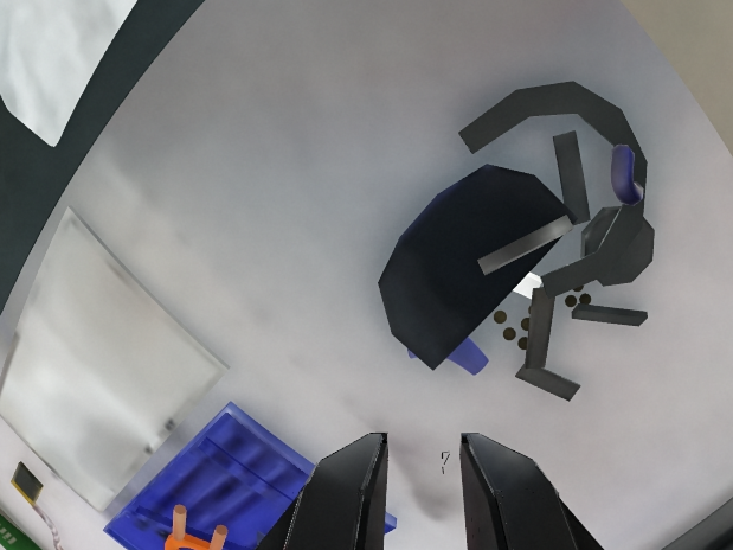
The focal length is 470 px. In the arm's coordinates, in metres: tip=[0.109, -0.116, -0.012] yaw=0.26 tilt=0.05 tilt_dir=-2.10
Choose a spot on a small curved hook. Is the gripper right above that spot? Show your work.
Small curved hook: pixel (619, 181)
Going straight down, the gripper lands at: (426, 359)
Offset right in the image: about 0.045 m
Offset up in the image: about 0.043 m
Image right, in the arm's axes = (cos(yaw), sin(yaw)) = (cos(0.26), sin(0.26)) = (0.966, 0.257)
Image up, in the arm's axes = (-sin(yaw), cos(yaw)) = (-0.257, 0.966)
Move = offset right * image right + offset up * image up = 0.045 * (0.966, 0.257) + 0.043 * (-0.257, 0.966) = (0.032, 0.053) m
Target = tip + move = (0.109, -0.116) + (0.032, 0.053) = (0.141, -0.063) m
Distance to move = sqrt(0.032^2 + 0.053^2) = 0.062 m
Lined up (within 0.02 m)? 0.062 >= 0.02, so no
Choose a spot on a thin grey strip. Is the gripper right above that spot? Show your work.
Thin grey strip: pixel (503, 255)
Going straight down, the gripper lands at: (426, 359)
Offset right in the image: about 0.017 m
Offset up in the image: about 0.026 m
Image right, in the arm's axes = (cos(yaw), sin(yaw)) = (cos(0.26), sin(0.26)) = (0.966, 0.257)
Image up, in the arm's axes = (-sin(yaw), cos(yaw)) = (-0.257, 0.966)
Move = offset right * image right + offset up * image up = 0.017 * (0.966, 0.257) + 0.026 * (-0.257, 0.966) = (0.010, 0.029) m
Target = tip + move = (0.109, -0.116) + (0.010, 0.029) = (0.119, -0.087) m
Distance to move = sqrt(0.010^2 + 0.029^2) = 0.031 m
Lined up (within 0.02 m)? 0.031 >= 0.02, so no
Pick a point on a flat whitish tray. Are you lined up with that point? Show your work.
Flat whitish tray: pixel (137, 365)
Going straight down, the gripper lands at: (426, 359)
Offset right in the image: about -0.093 m
Offset up in the image: about -0.020 m
Image right, in the arm's axes = (cos(yaw), sin(yaw)) = (cos(0.26), sin(0.26)) = (0.966, 0.257)
Image up, in the arm's axes = (-sin(yaw), cos(yaw)) = (-0.257, 0.966)
Move = offset right * image right + offset up * image up = -0.093 * (0.966, 0.257) + (-0.020) * (-0.257, 0.966) = (-0.085, -0.043) m
Target = tip + move = (0.109, -0.116) + (-0.085, -0.043) = (0.024, -0.159) m
Distance to move = sqrt((-0.085)^2 + (-0.043)^2) = 0.095 m
Lined up (within 0.02 m)? 0.095 >= 0.02, so no
